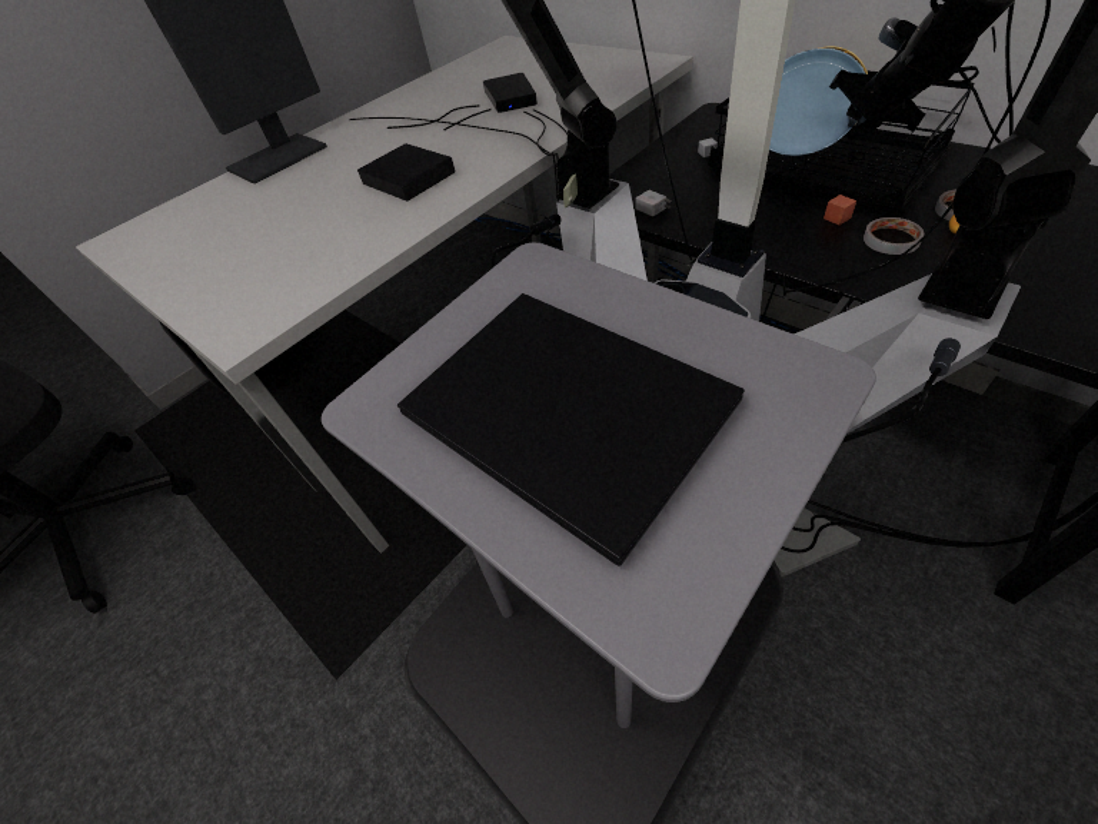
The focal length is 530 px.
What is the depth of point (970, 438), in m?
1.44
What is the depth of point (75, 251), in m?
1.56
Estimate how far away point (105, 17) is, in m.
1.40
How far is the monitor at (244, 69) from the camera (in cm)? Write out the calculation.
Actual size ~ 27.3 cm
Edge pixels: (197, 93), (301, 42)
Size in pixels = sqrt((301 - 197)**2 + (93 - 42)**2) = 116 px
Distance = focal length * actual size / size in pixels = 530 * 27.3 / 116 = 124.7 cm
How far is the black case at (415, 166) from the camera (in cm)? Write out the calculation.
Actual size ~ 15.7 cm
Edge pixels: (376, 188), (440, 153)
Size in pixels = sqrt((440 - 376)**2 + (188 - 153)**2) = 73 px
Distance = focal length * actual size / size in pixels = 530 * 15.7 / 73 = 114.0 cm
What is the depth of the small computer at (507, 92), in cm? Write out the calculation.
Actual size ~ 11.7 cm
Edge pixels: (488, 97), (533, 87)
Size in pixels = sqrt((533 - 488)**2 + (97 - 87)**2) = 46 px
Distance = focal length * actual size / size in pixels = 530 * 11.7 / 46 = 134.8 cm
